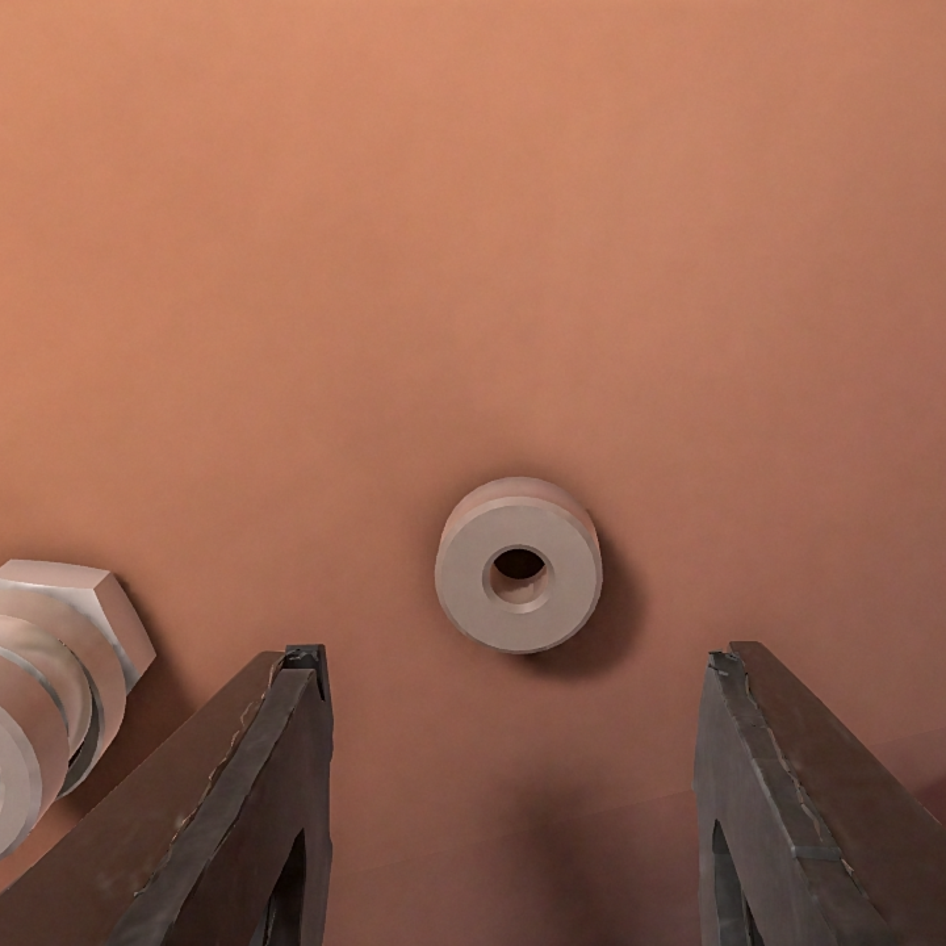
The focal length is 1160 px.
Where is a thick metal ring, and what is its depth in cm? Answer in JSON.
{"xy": [498, 620], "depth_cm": 11.8}
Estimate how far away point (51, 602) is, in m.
0.117
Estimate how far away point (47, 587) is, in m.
0.119
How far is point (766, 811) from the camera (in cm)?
6.6
